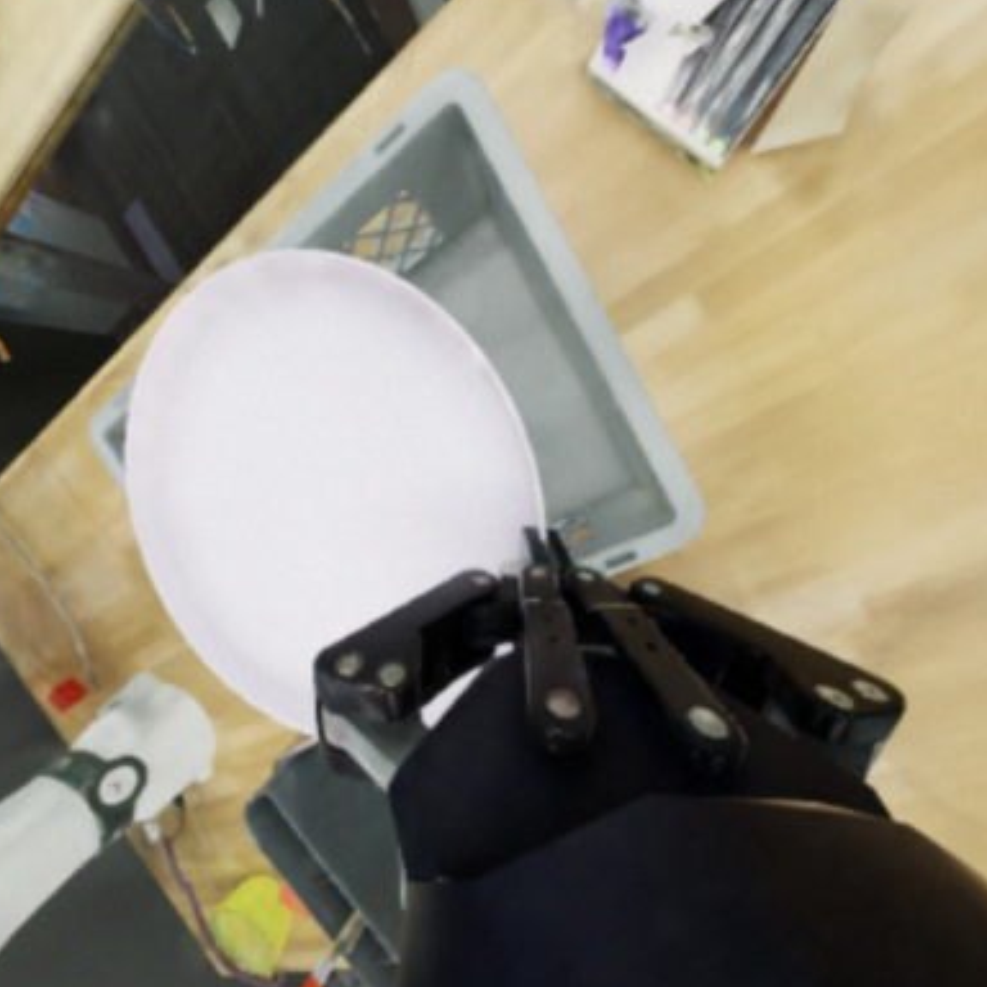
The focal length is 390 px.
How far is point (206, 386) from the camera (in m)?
0.22
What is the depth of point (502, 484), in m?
0.17
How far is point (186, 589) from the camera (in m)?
0.25
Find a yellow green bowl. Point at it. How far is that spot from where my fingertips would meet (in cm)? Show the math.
Where the fingertips would meet: pixel (538, 549), depth ~ 17.1 cm
Yellow green bowl: pixel (258, 918), depth ~ 55.4 cm
Forward = object depth - fingertip depth = 55.4 - 17.1 = 38.3 cm
Right of the fingertips ~ -31.9 cm
Down from the fingertips ~ 56.9 cm
Total distance = sqrt(forward**2 + right**2 + down**2) = sqrt(38.3**2 + (-31.9)**2 + 56.9**2) = 75.6 cm
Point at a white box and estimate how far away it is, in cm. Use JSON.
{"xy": [720, 73], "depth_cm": 26.2}
